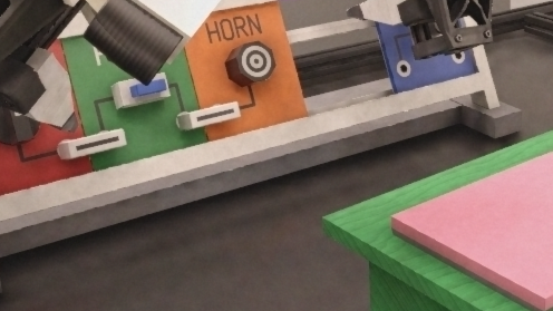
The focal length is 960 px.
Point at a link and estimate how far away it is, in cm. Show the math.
Pixel: (113, 141)
Endpoints: (59, 152), (124, 136)
Apparent size = √((124 − 59)² + (152 − 136)²) = 67 px
Actual size ≈ 4.1 cm
Depth = focal length × actual size ÷ apparent size = 960 × 4.1 ÷ 67 = 58.7 cm
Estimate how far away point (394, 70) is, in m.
0.758
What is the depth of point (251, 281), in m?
0.579
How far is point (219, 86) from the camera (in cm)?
67.7
